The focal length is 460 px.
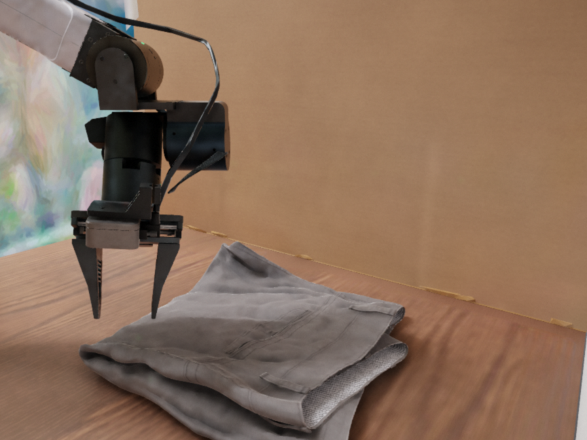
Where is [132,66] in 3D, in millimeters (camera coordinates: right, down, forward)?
(-149, -142, 429)

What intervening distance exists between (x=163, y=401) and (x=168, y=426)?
0.021 metres

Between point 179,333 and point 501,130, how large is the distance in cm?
45.2

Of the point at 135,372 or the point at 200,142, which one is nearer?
the point at 135,372

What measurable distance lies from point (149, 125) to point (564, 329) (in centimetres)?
54.7

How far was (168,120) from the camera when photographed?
0.465 m

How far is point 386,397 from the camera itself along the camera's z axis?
1.440 ft

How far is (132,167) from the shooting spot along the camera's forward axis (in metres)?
0.465

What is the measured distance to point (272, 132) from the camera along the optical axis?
0.771m

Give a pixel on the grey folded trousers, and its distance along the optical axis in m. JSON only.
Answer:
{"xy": [242, 341], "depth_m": 0.478}

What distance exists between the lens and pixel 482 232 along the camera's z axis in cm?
61.7

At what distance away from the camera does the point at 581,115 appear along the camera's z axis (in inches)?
20.86

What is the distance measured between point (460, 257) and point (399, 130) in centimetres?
19.4

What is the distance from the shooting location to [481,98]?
584mm

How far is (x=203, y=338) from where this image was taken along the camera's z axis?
46.9 cm

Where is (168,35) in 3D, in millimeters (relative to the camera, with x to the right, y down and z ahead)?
(-230, -339, 854)

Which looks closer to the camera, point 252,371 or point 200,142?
point 252,371

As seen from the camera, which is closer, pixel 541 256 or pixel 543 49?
pixel 543 49
